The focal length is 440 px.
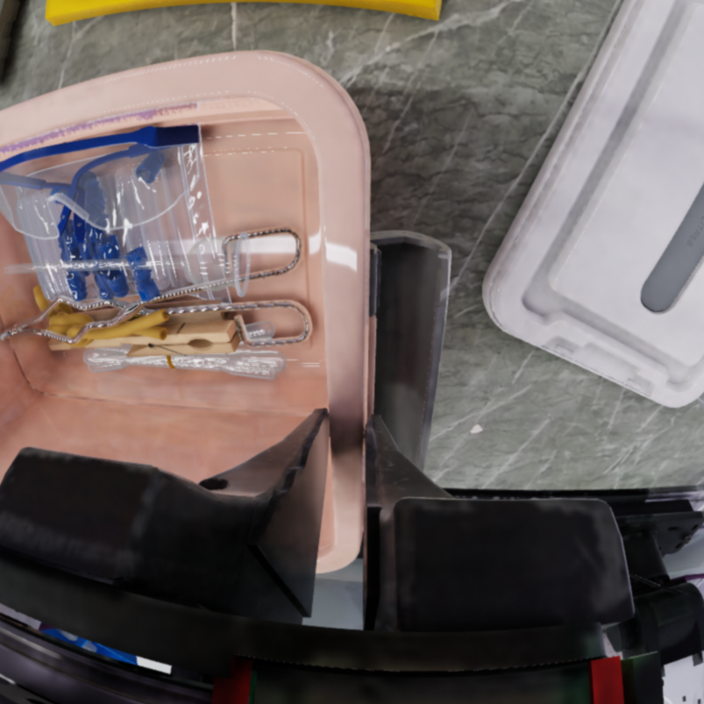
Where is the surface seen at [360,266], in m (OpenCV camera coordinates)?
(0.002, -0.022, 0.110)

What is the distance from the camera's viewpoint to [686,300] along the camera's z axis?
0.763 ft

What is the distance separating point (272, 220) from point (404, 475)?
0.197 meters

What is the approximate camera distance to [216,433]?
262mm

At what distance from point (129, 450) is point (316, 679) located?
0.267 metres

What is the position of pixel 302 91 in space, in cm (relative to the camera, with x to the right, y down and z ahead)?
(-1.2, -5.9, 8.7)

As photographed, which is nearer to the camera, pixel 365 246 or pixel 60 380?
pixel 365 246

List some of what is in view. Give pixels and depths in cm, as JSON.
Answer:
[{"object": "white box lid", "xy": [631, 165], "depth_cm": 19.5}, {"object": "clear flared tube", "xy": [216, 266], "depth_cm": 22.3}, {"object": "yellow rubber tubing", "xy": [149, 325], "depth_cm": 25.9}, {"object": "safety goggles", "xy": [169, 162], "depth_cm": 20.0}]

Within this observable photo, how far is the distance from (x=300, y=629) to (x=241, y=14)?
0.265 meters

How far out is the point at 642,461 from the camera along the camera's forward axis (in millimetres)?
339

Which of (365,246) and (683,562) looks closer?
(365,246)

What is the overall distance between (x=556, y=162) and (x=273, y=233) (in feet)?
0.540

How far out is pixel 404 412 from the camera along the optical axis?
0.172 m

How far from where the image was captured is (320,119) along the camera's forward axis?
0.091 m

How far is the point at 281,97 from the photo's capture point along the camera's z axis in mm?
89

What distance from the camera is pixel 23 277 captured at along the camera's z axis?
0.880ft

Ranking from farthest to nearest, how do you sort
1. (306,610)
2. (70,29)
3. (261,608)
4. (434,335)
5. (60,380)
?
1. (60,380)
2. (70,29)
3. (434,335)
4. (306,610)
5. (261,608)

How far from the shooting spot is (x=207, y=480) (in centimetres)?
7.9
